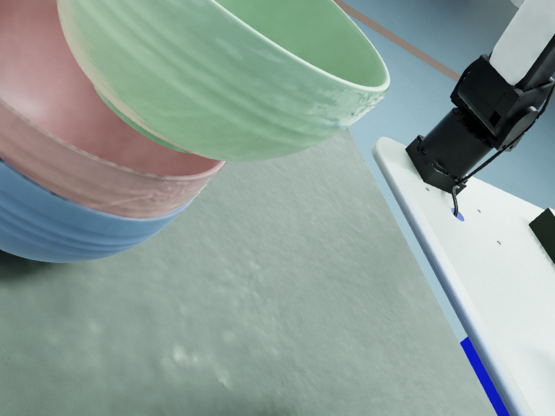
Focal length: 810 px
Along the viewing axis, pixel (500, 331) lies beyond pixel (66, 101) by 28cm.
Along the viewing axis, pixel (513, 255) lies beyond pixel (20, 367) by 53cm.
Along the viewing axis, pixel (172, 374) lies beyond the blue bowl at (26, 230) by 7cm.
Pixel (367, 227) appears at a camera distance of 70cm.
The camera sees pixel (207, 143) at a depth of 30cm.
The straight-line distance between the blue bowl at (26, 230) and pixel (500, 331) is 50cm.
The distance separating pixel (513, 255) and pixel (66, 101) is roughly 59cm.
